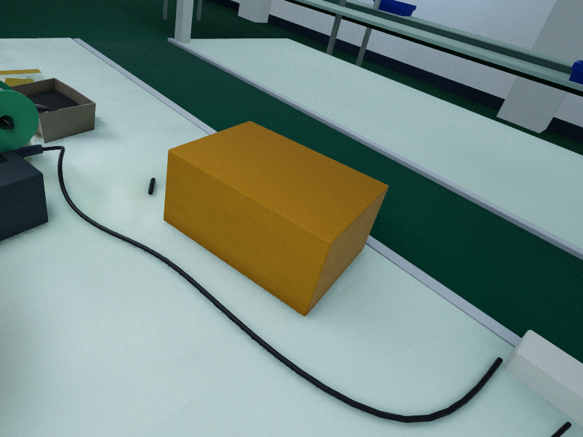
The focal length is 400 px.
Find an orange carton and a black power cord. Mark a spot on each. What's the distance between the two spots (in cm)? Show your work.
Orange carton: at (323, 225), depth ~ 40.7 cm
Black power cord: at (436, 415), depth ~ 36.5 cm
Difference in the image plane ~ 19.6 cm
Depth difference = 40.7 - 36.5 = 4.2 cm
Straight-line distance = sqrt(difference in the image plane**2 + depth difference**2) = sqrt(19.6**2 + 4.2**2) = 20.0 cm
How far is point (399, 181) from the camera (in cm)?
78.6
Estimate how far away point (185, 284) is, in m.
0.451
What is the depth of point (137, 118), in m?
0.798
